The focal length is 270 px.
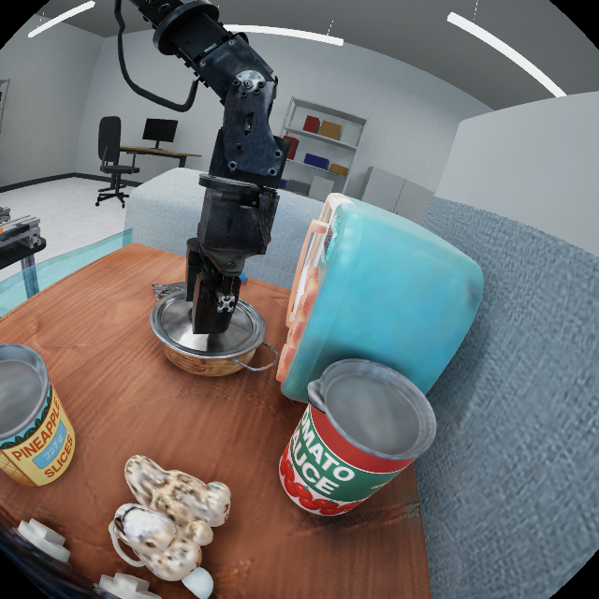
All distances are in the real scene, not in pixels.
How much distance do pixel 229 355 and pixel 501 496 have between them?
204mm

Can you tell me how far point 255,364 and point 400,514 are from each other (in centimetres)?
17.4

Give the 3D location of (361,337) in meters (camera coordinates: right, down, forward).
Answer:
(0.035, 0.021, 0.147)

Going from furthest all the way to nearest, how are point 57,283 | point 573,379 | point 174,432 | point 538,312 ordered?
point 57,283
point 174,432
point 538,312
point 573,379

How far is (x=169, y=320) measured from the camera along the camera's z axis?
0.669ft

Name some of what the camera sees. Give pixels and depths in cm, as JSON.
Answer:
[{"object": "tomato sauce can", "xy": [326, 465], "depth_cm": 10.8}, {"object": "leopard plush toy", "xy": [165, 520], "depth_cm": 7.8}, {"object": "teal toy microwave", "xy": [413, 289], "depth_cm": 13.6}, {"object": "silver pan", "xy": [188, 362], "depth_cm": 19.1}]

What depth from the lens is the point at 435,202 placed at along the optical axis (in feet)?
0.965

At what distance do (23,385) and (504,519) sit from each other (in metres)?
0.268

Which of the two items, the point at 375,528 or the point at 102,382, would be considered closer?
the point at 375,528

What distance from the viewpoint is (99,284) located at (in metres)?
0.256

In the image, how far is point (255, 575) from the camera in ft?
0.281

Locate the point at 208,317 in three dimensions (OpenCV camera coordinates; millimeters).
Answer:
(-67, 13, 188)

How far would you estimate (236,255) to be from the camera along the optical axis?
0.551 ft

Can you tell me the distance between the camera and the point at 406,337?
0.480 ft

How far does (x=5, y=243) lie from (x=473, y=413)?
51.5 cm

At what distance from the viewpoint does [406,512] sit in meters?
0.137

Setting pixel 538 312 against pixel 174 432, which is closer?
pixel 538 312

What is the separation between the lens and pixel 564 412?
0.252ft
